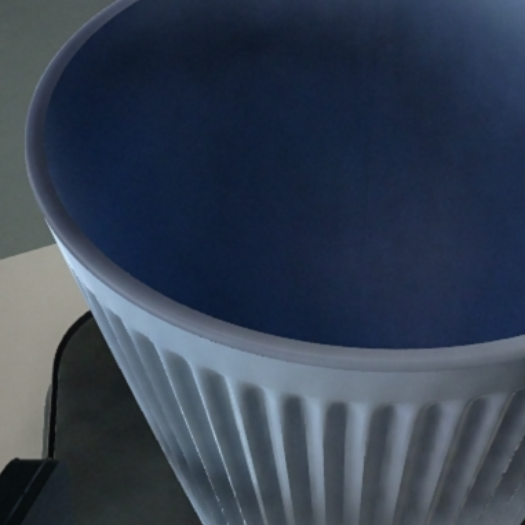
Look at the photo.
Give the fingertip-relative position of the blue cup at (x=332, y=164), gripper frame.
0.6 centimeters left, 4.2 centimeters up and 3.6 centimeters forward

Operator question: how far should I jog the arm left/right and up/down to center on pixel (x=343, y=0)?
0.5 centimeters left and 6.9 centimeters up

